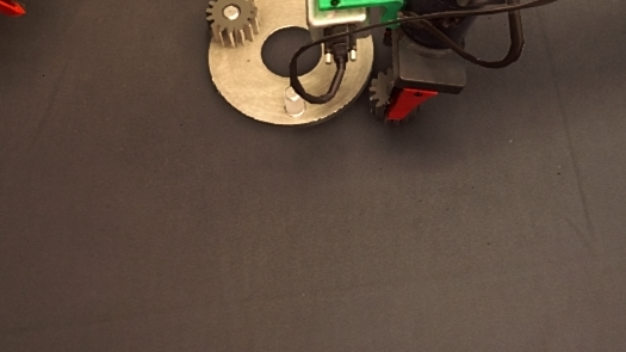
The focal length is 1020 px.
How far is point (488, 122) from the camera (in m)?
0.84
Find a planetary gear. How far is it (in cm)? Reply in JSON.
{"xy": [246, 30], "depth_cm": 84.4}
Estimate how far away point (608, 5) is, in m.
0.90
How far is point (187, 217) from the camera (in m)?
0.79
